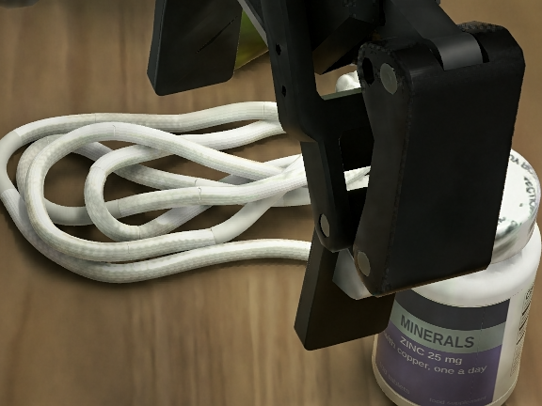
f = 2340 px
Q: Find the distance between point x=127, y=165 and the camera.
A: 78 cm
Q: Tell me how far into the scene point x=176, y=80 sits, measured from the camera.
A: 59 cm
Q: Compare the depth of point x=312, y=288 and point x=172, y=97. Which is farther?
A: Point x=172, y=97
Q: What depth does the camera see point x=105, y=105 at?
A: 80 cm
